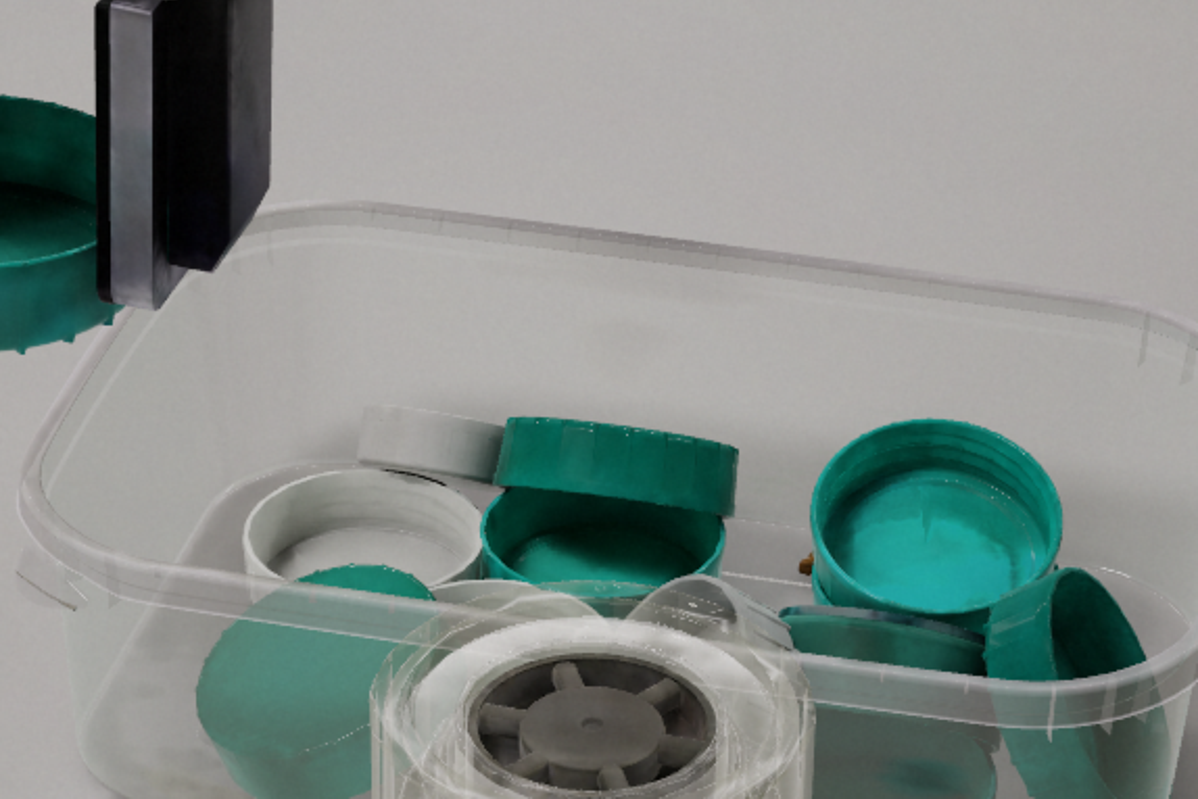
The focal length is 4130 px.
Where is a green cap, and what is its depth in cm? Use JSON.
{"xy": [564, 445], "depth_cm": 67.4}
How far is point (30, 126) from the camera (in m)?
0.471
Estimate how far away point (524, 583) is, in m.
0.668
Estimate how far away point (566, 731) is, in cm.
43.5
